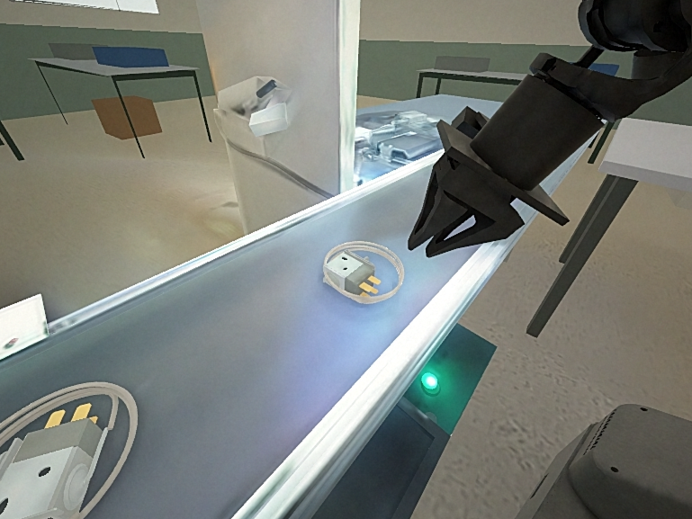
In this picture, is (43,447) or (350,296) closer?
(43,447)

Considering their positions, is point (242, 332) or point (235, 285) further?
point (235, 285)

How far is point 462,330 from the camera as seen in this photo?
57.4 centimetres

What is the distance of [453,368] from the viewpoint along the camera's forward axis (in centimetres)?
51.3

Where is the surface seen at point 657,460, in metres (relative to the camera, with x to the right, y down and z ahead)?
(0.564, 0.356, 0.545)

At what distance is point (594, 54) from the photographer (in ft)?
0.594

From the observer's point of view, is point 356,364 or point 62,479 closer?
point 62,479

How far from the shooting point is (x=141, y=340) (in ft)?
0.780

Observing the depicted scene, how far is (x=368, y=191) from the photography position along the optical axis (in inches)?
17.99

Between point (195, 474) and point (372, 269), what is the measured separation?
0.629 ft

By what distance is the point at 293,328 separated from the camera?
25.0 centimetres

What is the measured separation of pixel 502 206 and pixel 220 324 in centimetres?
24.5

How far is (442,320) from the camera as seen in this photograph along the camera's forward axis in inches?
10.00

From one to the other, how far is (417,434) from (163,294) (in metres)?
0.383

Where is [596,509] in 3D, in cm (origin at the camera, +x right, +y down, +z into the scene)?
(48.7, 47.9, 59.7)

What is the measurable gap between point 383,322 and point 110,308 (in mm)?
242

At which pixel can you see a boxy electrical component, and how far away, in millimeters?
(30, 490), 147 millimeters

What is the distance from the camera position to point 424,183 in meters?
0.497
